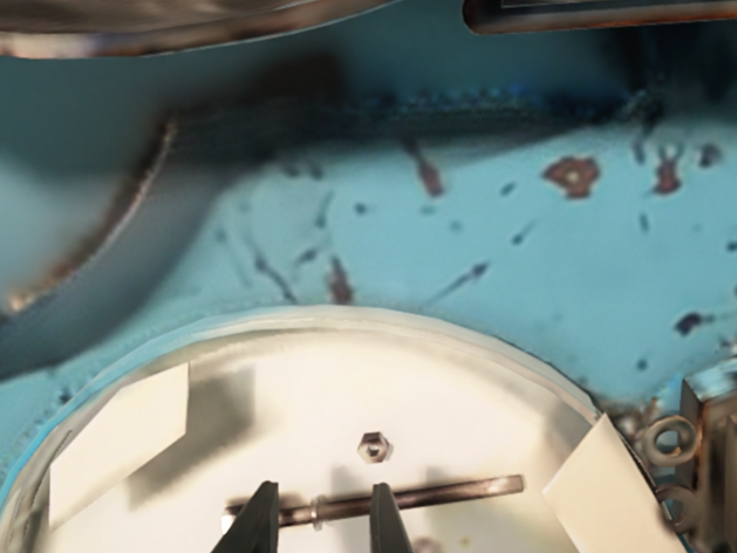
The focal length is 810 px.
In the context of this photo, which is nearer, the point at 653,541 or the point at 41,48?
the point at 41,48

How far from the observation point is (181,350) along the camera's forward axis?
7.16 inches

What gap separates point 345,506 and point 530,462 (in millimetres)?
43

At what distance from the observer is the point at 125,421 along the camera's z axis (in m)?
0.160

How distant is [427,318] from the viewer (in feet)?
0.560

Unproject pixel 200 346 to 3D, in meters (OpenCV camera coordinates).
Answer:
(-0.037, 0.016, 0.181)

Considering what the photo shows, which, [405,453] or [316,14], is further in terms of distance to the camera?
[405,453]

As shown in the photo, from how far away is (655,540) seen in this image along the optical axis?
16.3 cm

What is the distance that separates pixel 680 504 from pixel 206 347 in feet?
0.361

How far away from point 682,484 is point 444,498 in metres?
0.052

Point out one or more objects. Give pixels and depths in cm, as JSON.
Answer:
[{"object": "long bolt", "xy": [483, 491], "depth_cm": 18.0}, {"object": "small nut", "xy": [381, 445], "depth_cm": 18.0}]

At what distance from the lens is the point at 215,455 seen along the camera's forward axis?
18.8cm

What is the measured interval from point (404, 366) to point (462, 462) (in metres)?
0.026

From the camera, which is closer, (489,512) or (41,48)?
(41,48)

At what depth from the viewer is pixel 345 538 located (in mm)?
191

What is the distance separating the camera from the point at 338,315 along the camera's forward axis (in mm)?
165

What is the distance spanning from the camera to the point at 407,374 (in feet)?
0.589

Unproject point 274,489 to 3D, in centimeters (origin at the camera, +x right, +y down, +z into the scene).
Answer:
(-1.7, 3.9, 15.1)
